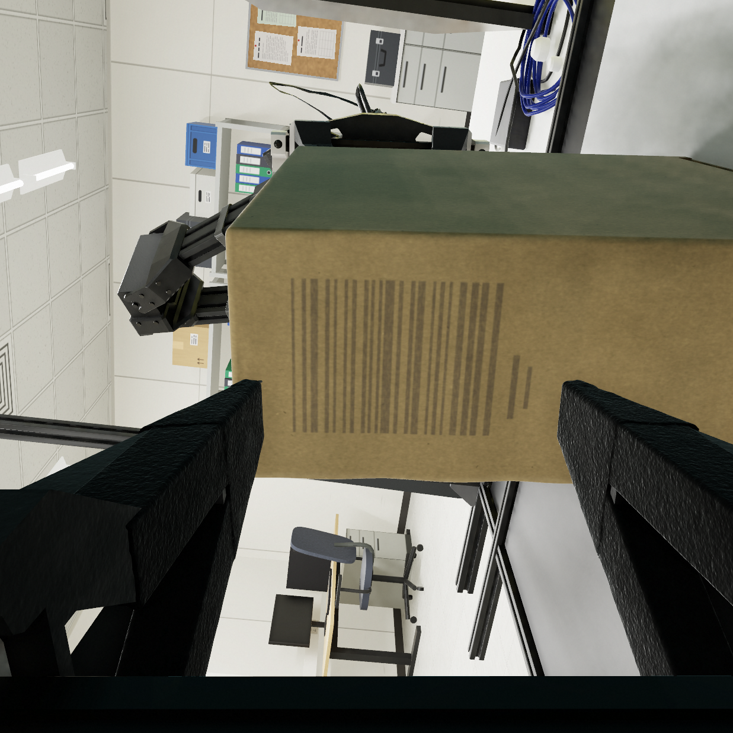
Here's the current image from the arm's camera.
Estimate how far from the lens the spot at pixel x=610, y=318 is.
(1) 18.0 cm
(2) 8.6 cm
1
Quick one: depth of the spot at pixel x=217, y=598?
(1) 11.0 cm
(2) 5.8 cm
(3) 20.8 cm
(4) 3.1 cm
1
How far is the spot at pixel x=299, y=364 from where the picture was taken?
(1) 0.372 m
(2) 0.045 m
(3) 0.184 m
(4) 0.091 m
3
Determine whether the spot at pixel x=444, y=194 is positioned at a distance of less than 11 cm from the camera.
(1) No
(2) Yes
1
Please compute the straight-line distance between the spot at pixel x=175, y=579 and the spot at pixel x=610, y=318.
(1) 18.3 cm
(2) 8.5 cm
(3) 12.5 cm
3
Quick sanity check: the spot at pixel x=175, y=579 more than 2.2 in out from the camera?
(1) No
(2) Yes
2
